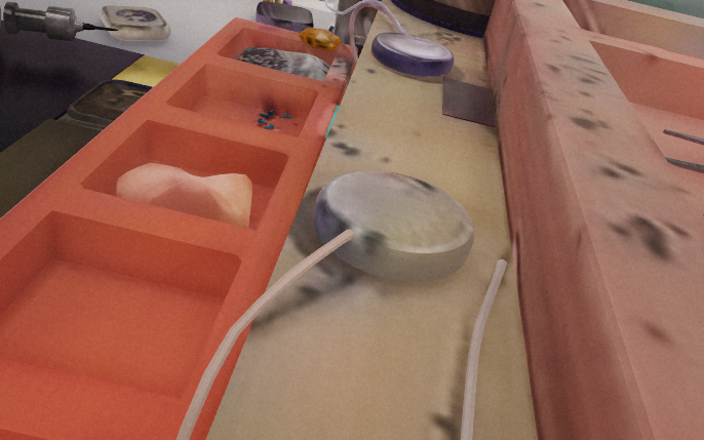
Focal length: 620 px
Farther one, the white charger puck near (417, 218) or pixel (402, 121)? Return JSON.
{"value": "pixel (402, 121)"}
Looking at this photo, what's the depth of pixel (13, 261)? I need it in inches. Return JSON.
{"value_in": 7}
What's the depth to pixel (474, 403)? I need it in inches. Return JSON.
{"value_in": 4}
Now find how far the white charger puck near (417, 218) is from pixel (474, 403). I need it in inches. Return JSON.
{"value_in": 2}
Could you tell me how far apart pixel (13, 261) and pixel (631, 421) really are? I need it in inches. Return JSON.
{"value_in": 7}
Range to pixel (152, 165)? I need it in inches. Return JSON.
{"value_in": 9}
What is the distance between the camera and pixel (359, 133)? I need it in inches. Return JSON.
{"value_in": 8}
